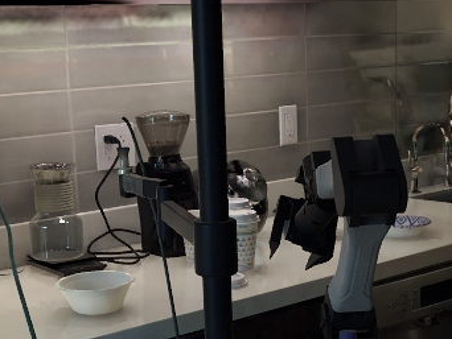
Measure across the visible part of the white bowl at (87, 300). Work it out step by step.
Physical size: about 11.9 cm
Edges: (64, 296), (127, 289)
Size in pixels = sqrt((127 - 64)^2 + (296 - 289)^2) = 63 px
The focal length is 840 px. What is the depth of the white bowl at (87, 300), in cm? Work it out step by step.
Distance = focal length * physical size / size in pixels = 840 * 11.9 / 63 = 158.7 cm
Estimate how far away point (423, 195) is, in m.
2.693
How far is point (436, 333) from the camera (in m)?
1.972
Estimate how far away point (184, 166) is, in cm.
203.9
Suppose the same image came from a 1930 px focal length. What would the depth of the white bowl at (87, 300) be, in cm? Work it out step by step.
Distance = focal length * physical size / size in pixels = 1930 * 11.9 / 63 = 364.6 cm
